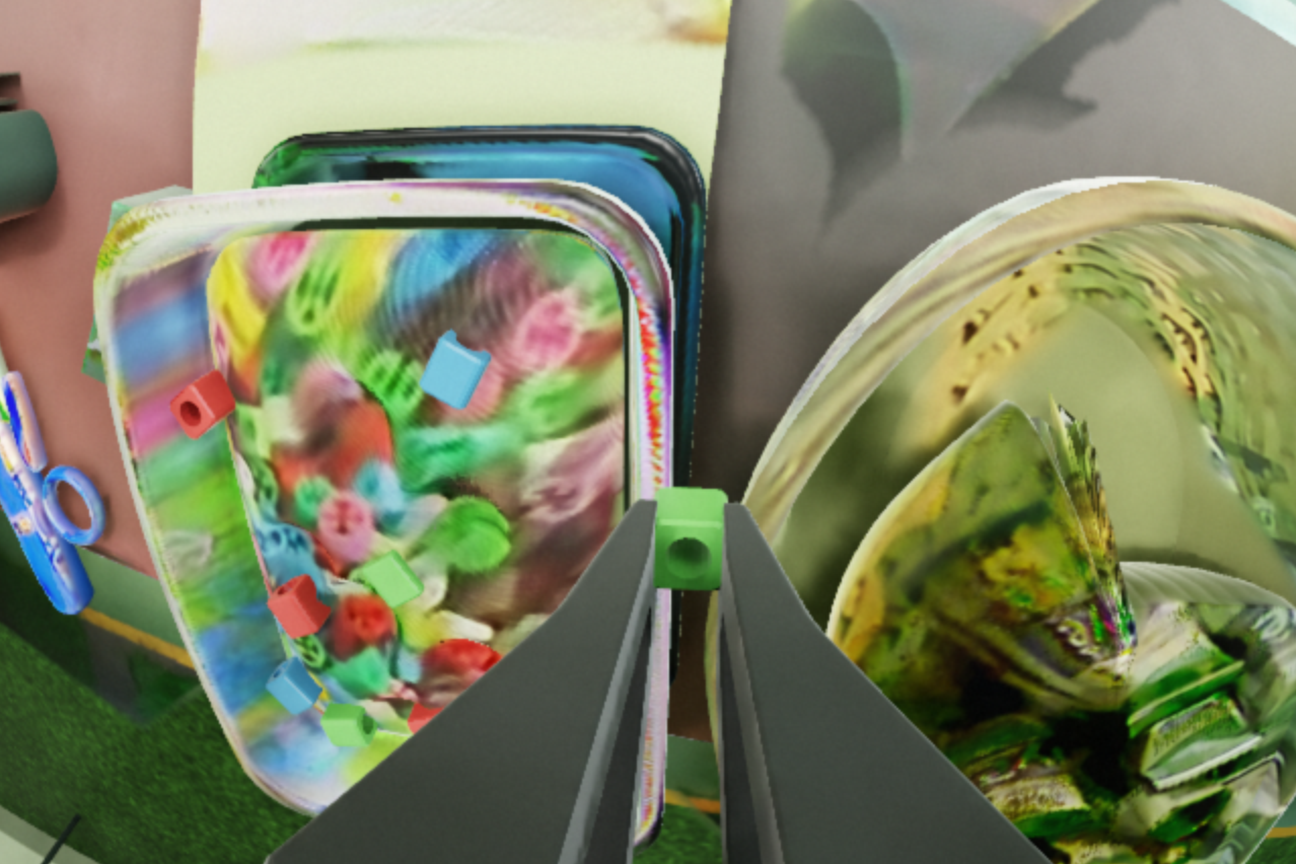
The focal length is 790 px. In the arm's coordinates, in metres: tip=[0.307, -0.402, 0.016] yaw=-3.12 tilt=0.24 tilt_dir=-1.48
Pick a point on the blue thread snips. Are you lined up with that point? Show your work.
Blue thread snips: at (45, 534)
Spot straight below the gripper: (705, 330)
Offset right in the picture ≈ -0.254 m
Offset up in the picture ≈ -0.085 m
Picture right, in the arm's axes = (cos(yaw), sin(yaw)) = (cos(-3.12), sin(-3.12)) = (-1.000, -0.022)
Picture up, in the arm's axes = (-sin(yaw), cos(yaw)) = (0.022, -1.000)
Move = offset right × picture right + offset up × picture up = -0.254 × (-1.000, -0.022) + (-0.085) × (0.022, -1.000) = (0.252, 0.091) m
New position = tip + move = (0.307, -0.402) + (0.252, 0.091) = (0.559, -0.311) m
Length of the move = √(0.252² + 0.091²) = 0.268 m
Lined up (within 0.02 m)? 0.268 ≥ 0.02, so no
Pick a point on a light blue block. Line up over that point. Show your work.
Light blue block: at (451, 386)
Spot straight below the gripper: (705, 330)
Offset right in the picture ≈ -0.049 m
Offset up in the picture ≈ 0.005 m, after correcting for the viewing angle (in raw pixels, the point is below the landing spot)
Picture right, in the arm's axes = (cos(yaw), sin(yaw)) = (cos(-3.12), sin(-3.12)) = (-1.000, -0.022)
Picture up, in the arm's axes = (-sin(yaw), cos(yaw)) = (0.022, -1.000)
Move = offset right × picture right + offset up × picture up = -0.049 × (-1.000, -0.022) + 0.005 × (0.022, -1.000) = (0.049, -0.004) m
New position = tip + move = (0.307, -0.402) + (0.049, -0.004) = (0.356, -0.406) m
Length of the move = √(0.049² + (-0.004)²) = 0.049 m
Lined up to begin with (within 0.02 m)? 0.049 ≥ 0.02, so no
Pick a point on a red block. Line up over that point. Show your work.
Red block: at (195, 406)
Spot straight below the gripper: (705, 330)
Offset right in the picture ≈ -0.117 m
Offset up in the picture ≈ -0.004 m
Picture right, in the arm's axes = (cos(yaw), sin(yaw)) = (cos(-3.12), sin(-3.12)) = (-1.000, -0.022)
Picture up, in the arm's axes = (-sin(yaw), cos(yaw)) = (0.022, -1.000)
Move = offset right × picture right + offset up × picture up = -0.117 × (-1.000, -0.022) + (-0.004) × (0.022, -1.000) = (0.117, 0.007) m
New position = tip + move = (0.307, -0.402) + (0.117, 0.007) = (0.424, -0.395) m
Length of the move = √(0.117² + 0.007²) = 0.117 m
Lined up to begin with (within 0.02 m)? 0.117 ≥ 0.02, so no
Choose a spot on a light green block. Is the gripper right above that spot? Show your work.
Light green block: at (388, 585)
Spot straight below the gripper: (705, 330)
Offset right in the picture ≈ -0.069 m
Offset up in the picture ≈ -0.045 m
Picture right, in the arm's axes = (cos(yaw), sin(yaw)) = (cos(-3.12), sin(-3.12)) = (-1.000, -0.022)
Picture up, in the arm's axes = (-sin(yaw), cos(yaw)) = (0.022, -1.000)
Move = offset right × picture right + offset up × picture up = -0.069 × (-1.000, -0.022) + (-0.045) × (0.022, -1.000) = (0.068, 0.047) m
New position = tip + move = (0.307, -0.402) + (0.068, 0.047) = (0.375, -0.355) m
Length of the move = √(0.068² + 0.047²) = 0.083 m
Lined up (within 0.02 m)? 0.083 ≥ 0.02, so no
